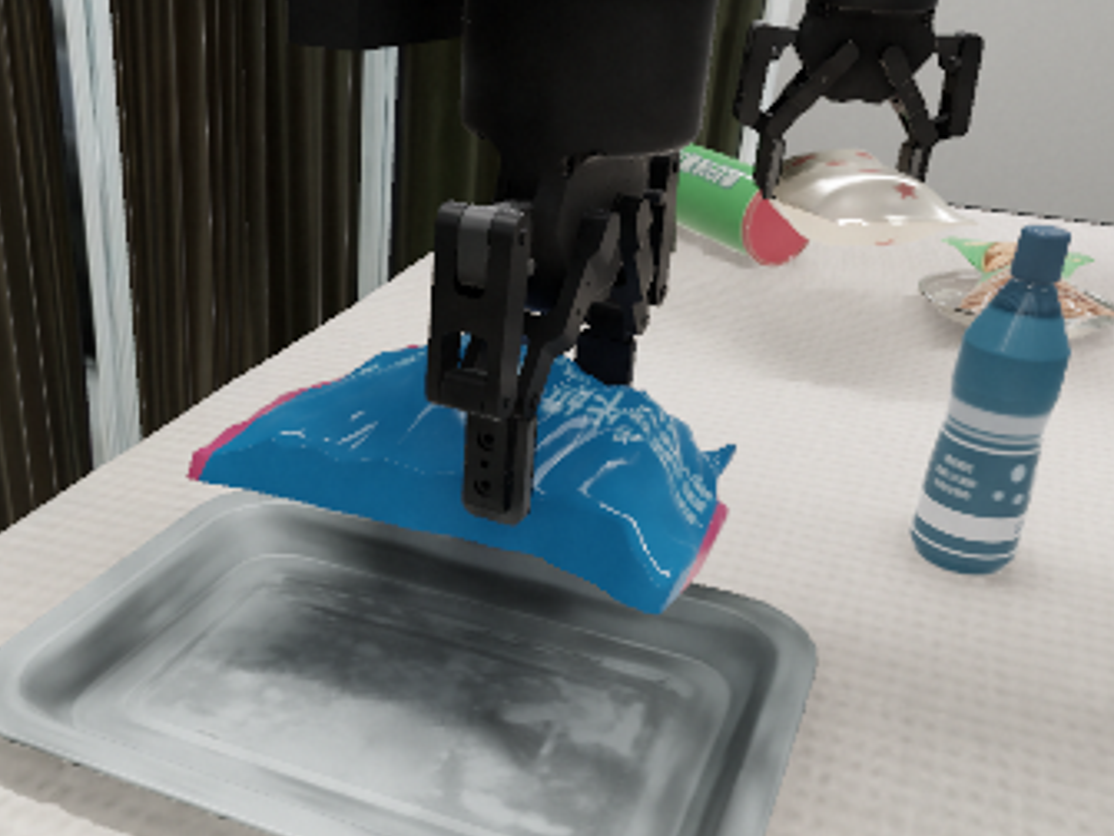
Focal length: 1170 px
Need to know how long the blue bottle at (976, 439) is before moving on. That's around 0.13 m.
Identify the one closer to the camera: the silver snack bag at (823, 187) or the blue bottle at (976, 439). The blue bottle, it seems.
